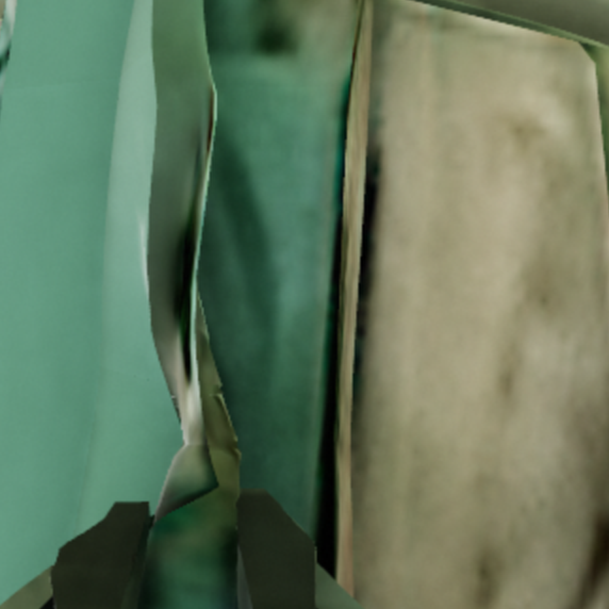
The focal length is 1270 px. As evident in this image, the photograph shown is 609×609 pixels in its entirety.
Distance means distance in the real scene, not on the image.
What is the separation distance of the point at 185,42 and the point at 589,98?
50 mm

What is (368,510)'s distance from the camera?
0.166 m

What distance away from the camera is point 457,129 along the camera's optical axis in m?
0.164

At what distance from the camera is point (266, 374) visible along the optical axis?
17.0 centimetres

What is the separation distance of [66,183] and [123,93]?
0.020 m

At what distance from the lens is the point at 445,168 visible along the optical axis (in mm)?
164

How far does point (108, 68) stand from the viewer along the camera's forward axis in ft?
0.604

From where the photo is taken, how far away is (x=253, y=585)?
127mm

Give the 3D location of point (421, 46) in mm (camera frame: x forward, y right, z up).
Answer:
(168, 15, 34)

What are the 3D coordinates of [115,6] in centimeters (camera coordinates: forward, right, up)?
(18.5, -2.8, 4.4)

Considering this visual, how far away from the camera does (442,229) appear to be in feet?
0.537

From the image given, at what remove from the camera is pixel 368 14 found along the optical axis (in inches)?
6.77

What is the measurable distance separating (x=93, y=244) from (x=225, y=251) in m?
0.021

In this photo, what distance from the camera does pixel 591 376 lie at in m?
0.151

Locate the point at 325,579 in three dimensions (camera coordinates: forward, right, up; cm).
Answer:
(13.0, 0.2, -2.8)
